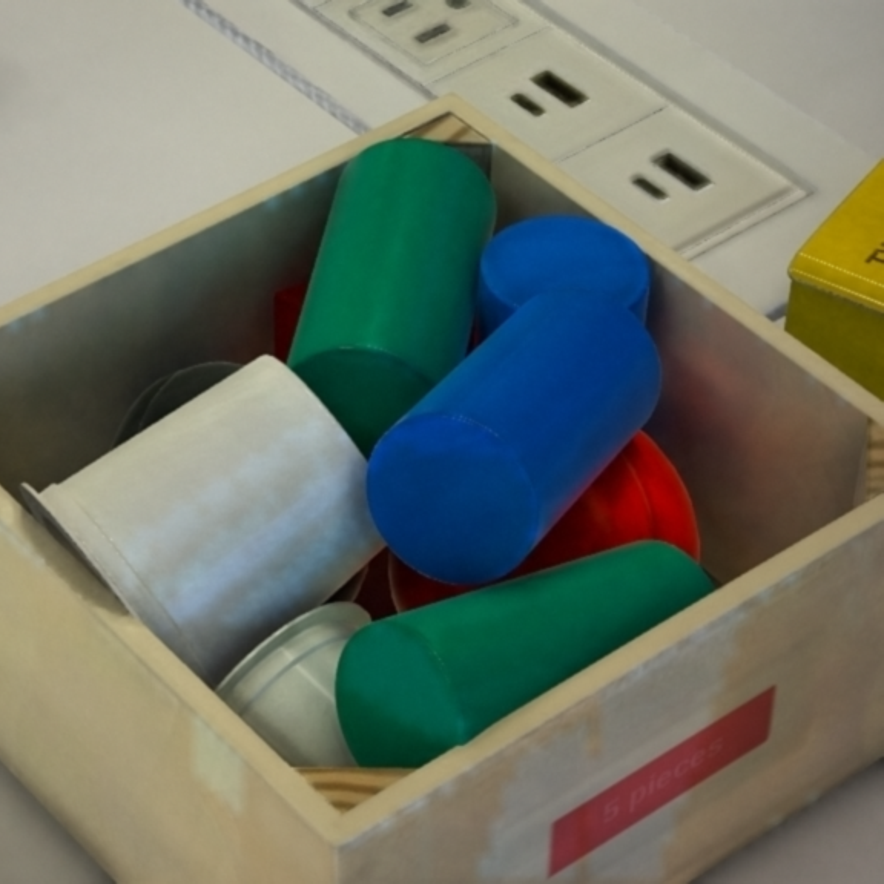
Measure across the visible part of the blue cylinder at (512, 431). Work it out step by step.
Real size: about 2.8 cm
Endpoints: (452, 371), (578, 497)
Size in pixels = sqrt((578 - 452)^2 + (497 - 371)^2) = 178 px
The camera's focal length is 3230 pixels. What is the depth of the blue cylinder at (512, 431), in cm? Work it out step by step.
Depth = focal length * real size / size in pixels = 3230 * 2.8 / 178 = 50.8 cm
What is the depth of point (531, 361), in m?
0.517
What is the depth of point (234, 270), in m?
0.582
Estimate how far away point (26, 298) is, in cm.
55.6
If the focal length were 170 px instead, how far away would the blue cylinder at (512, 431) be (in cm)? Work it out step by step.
Depth = focal length * real size / size in pixels = 170 * 2.8 / 178 = 2.7 cm
